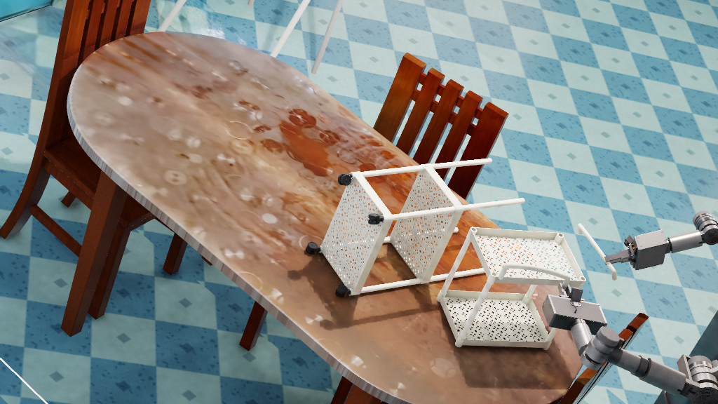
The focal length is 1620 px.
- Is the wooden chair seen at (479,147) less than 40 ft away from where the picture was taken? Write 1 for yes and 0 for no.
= 1
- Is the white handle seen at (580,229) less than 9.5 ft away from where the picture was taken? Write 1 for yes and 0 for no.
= 0
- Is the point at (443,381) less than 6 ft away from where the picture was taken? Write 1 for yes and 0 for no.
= 0
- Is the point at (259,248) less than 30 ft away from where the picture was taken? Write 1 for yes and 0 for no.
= 1
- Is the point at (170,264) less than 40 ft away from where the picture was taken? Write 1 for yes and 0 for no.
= 1
